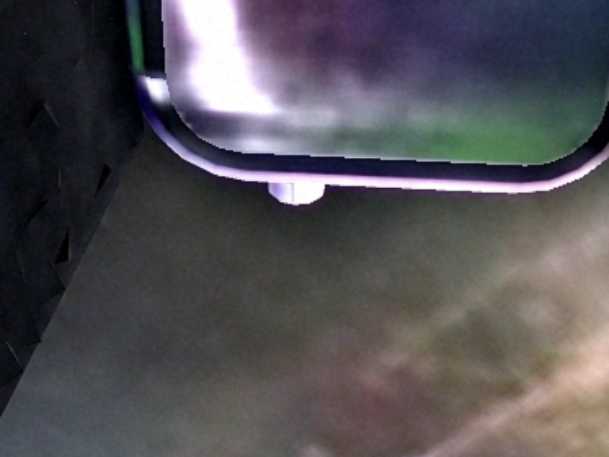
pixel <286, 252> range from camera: 0.113 m
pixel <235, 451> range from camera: 0.133 m
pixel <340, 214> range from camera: 0.109 m
